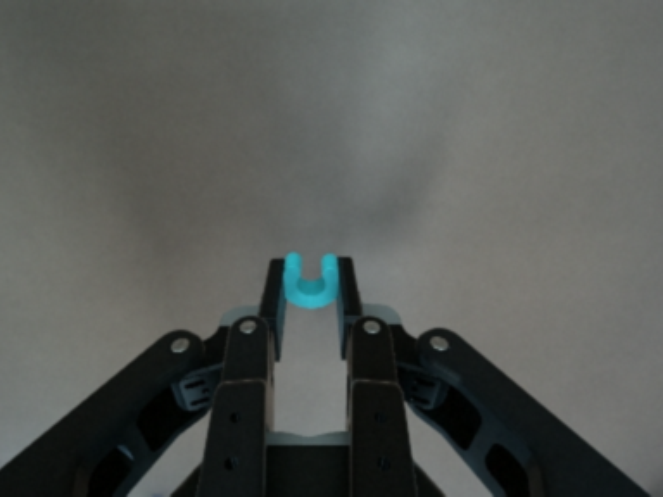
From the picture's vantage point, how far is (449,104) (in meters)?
0.130

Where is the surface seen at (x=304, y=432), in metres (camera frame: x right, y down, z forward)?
(-0.022, 0.141, 0.246)

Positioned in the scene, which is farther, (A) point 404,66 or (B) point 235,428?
(A) point 404,66

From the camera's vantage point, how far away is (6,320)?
174 mm

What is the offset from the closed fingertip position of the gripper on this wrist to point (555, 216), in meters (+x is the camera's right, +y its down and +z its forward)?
(0.114, -0.027, 0.019)

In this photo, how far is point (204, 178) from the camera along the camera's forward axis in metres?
0.139

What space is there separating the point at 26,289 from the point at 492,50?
24.6 centimetres

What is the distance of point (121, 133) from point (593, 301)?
25.1cm

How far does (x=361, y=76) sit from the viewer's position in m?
0.122

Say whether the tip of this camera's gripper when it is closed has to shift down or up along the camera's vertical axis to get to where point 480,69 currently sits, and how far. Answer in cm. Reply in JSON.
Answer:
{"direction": "up", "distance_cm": 7.8}

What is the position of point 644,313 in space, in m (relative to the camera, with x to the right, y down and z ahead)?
(0.178, 0.037, 0.195)

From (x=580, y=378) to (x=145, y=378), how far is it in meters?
0.263

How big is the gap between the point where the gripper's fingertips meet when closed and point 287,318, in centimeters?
5.5

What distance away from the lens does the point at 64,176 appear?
13.5 centimetres

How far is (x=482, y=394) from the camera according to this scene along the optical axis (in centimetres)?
8.0

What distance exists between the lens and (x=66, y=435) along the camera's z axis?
6.6cm

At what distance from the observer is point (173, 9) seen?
0.108m

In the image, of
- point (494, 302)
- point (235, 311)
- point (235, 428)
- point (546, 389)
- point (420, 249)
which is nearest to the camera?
point (235, 428)

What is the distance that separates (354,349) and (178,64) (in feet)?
0.387

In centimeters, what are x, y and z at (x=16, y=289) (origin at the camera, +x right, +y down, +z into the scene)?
(-17.0, 2.2, 16.4)

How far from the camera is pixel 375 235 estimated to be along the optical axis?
0.159 metres

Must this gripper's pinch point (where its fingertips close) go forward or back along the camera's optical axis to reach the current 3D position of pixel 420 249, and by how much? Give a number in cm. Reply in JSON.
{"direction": "forward", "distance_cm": 2.4}

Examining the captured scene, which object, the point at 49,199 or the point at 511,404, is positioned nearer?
the point at 511,404

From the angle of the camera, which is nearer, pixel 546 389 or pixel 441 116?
pixel 441 116

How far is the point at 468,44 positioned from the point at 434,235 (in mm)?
79

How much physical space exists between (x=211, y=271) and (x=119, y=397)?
94 mm

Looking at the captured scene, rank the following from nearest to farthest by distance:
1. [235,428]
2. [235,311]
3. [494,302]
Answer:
[235,428]
[235,311]
[494,302]
